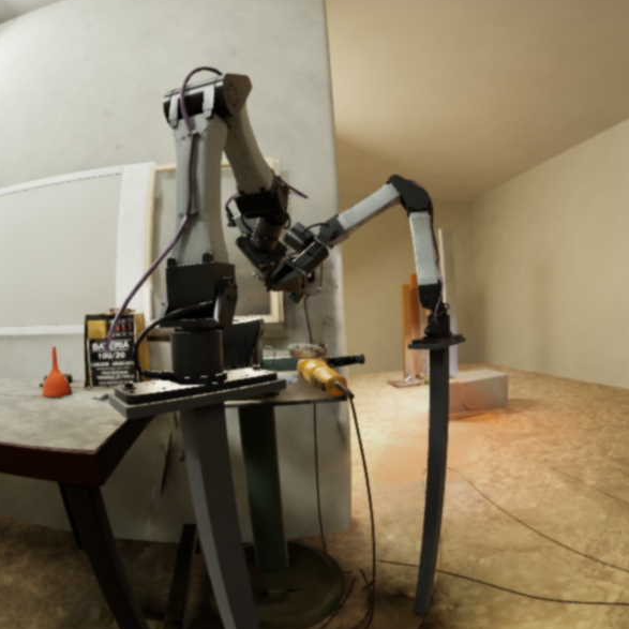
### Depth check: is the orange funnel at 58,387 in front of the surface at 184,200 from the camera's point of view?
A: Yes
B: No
B

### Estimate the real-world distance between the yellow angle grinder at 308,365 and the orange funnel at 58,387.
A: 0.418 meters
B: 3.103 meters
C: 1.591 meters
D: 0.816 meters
D

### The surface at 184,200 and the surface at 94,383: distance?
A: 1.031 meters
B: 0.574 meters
A

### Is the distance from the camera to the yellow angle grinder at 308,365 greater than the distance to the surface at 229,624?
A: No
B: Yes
B

